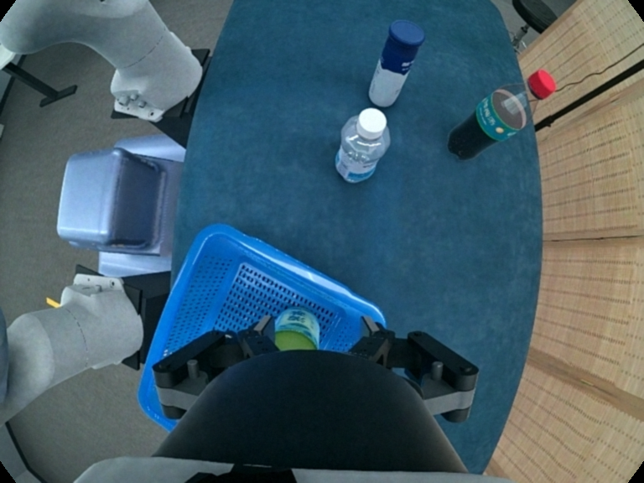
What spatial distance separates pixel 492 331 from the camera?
1.367 ft

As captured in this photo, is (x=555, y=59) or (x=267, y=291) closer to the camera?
(x=267, y=291)

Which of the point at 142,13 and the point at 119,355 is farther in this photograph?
the point at 119,355

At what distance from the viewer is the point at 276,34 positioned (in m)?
0.432

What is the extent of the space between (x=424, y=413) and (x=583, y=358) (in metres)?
1.097

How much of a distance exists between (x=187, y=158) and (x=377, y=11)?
20.41 inches

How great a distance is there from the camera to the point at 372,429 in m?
0.034

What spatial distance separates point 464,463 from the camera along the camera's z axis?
406 mm

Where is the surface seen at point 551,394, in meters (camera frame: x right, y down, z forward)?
(0.868, 0.579, 0.632)

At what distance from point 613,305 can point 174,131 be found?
1.402 meters

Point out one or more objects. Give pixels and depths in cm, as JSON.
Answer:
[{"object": "dark drink bottle", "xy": [518, 110], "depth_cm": 23.6}, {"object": "blue basket", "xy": [235, 247], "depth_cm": 36.7}, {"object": "clear water bottle", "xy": [360, 156], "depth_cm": 29.7}]

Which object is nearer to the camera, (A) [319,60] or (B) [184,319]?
(B) [184,319]

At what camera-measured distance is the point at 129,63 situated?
0.909ft

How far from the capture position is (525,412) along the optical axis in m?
0.711

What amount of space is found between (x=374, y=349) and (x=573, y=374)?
108.3 centimetres

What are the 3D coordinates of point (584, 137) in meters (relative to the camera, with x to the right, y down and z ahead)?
(1.060, -0.419, 0.655)

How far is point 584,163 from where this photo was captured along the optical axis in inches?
26.64

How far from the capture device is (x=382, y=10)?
437 mm
